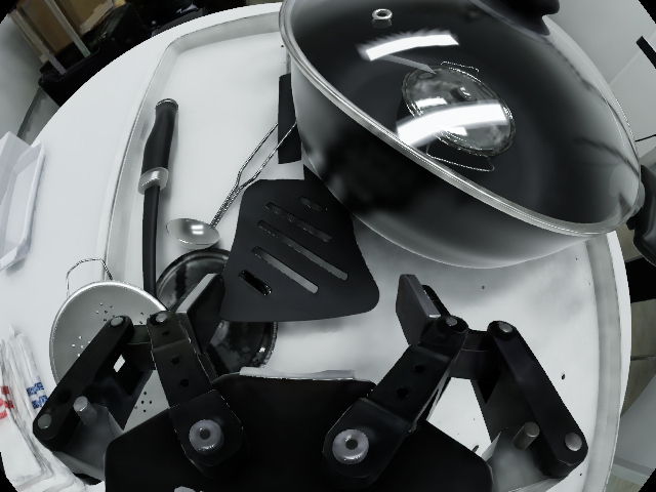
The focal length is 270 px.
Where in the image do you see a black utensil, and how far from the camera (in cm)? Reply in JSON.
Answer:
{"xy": [159, 148], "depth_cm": 17.5}

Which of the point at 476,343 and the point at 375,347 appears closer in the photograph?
the point at 476,343

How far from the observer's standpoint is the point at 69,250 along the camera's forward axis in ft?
0.600

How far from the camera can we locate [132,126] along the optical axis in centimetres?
19.0

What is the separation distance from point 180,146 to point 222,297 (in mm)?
158

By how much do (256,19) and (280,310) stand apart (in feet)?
1.020

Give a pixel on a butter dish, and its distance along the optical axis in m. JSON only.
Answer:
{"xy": [23, 248], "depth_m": 0.171}

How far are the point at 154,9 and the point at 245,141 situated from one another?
1518mm

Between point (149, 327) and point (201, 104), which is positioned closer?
point (149, 327)

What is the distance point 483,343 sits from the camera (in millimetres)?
77

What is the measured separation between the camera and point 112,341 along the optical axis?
0.066 metres

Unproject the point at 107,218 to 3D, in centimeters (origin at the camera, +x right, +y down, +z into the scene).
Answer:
(-18.0, -2.2, 17.1)

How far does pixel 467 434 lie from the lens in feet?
0.476

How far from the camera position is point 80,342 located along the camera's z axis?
12.2 cm

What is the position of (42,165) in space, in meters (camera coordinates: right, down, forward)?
(-0.381, -0.107, 0.209)

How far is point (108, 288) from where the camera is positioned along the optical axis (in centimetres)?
12.9

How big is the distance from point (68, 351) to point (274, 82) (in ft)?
0.902

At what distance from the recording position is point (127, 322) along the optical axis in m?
0.077

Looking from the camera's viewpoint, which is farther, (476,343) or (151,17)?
(151,17)
